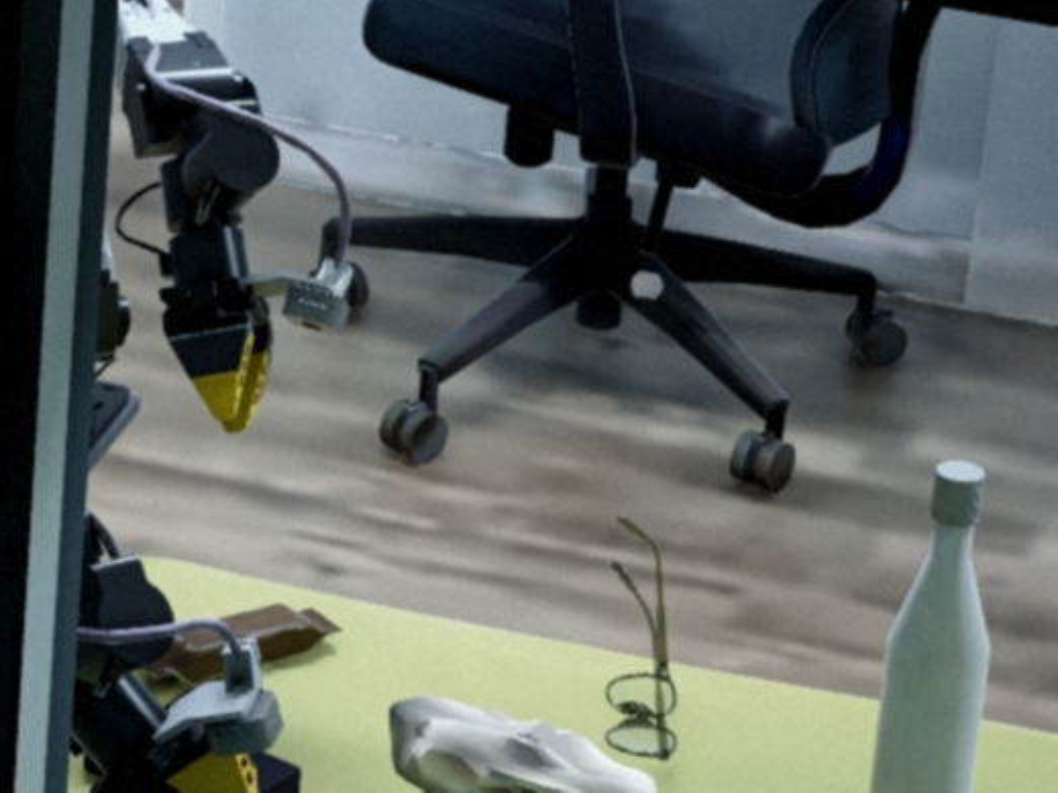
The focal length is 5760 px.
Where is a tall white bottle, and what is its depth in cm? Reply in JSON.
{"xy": [936, 755], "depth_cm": 400.0}
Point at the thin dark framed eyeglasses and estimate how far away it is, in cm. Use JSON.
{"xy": [645, 694], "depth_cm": 433.1}
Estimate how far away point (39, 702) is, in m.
3.291
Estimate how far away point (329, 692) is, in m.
4.311
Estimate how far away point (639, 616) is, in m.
6.127
